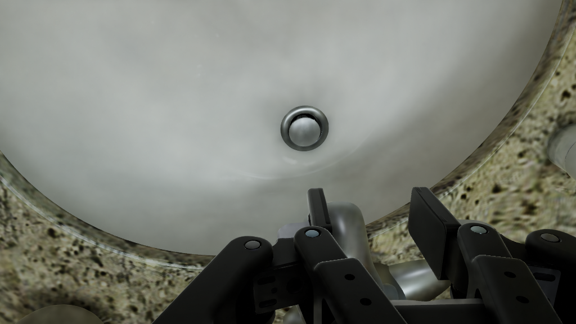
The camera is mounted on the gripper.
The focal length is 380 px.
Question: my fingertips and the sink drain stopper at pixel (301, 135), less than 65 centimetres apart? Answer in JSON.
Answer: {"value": true}

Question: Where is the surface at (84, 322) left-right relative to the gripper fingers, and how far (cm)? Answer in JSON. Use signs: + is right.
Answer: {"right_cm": -19.8}

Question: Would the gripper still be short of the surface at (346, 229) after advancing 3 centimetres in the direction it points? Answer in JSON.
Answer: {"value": true}

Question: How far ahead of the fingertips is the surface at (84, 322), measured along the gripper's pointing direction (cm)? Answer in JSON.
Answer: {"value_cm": 9.7}

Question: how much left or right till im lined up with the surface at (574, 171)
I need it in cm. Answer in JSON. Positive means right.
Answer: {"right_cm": 16.5}

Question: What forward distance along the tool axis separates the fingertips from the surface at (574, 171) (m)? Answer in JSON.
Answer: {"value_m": 0.096}

